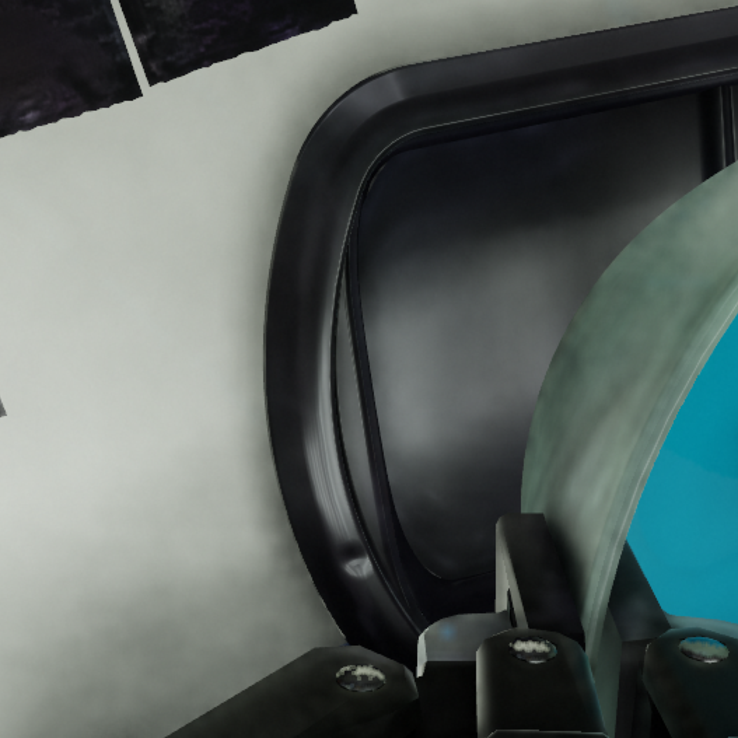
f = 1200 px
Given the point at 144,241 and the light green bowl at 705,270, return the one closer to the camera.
It looks like the light green bowl at 705,270 is nearer.
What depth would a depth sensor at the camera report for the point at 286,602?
It's about 29.9 cm away.
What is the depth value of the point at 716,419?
22.0 cm or so.
